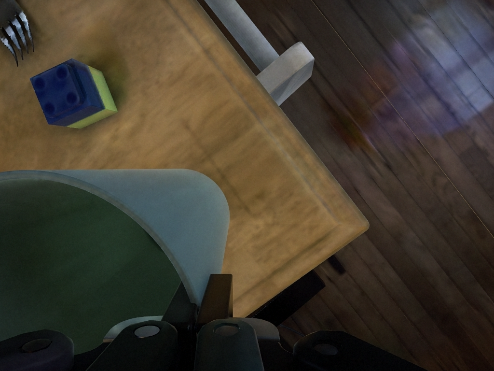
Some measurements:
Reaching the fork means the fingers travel 16.4 cm left, 15.3 cm up and 17.3 cm forward.
